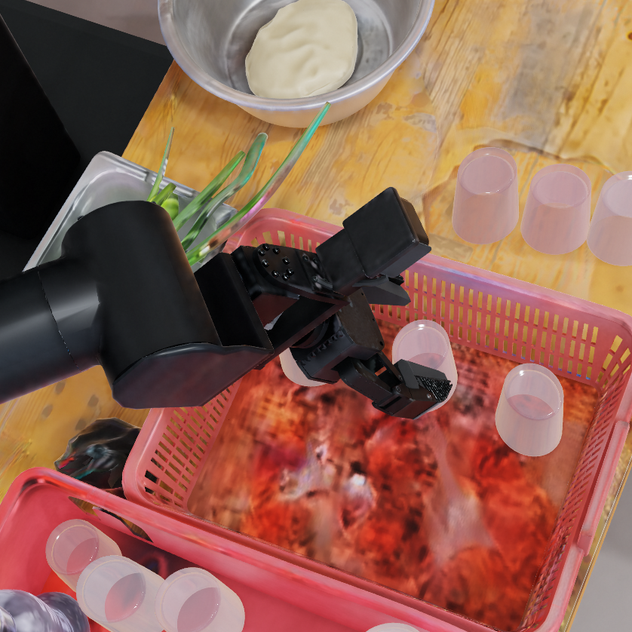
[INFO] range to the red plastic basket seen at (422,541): 1101mm
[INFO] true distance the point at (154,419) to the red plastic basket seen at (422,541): 265mm
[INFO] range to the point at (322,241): 1133mm
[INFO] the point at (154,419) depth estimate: 1066mm
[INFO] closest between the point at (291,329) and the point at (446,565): the point at (291,329)
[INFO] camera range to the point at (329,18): 1299mm
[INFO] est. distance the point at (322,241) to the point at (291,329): 237mm
